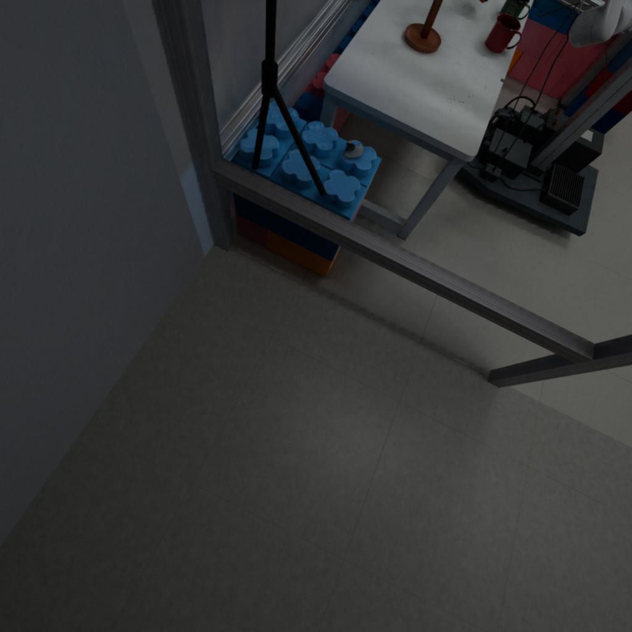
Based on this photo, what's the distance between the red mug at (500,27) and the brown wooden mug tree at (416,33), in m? 0.33m
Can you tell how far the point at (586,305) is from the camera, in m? 1.68m
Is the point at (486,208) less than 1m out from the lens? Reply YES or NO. NO
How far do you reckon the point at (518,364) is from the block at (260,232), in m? 1.20m
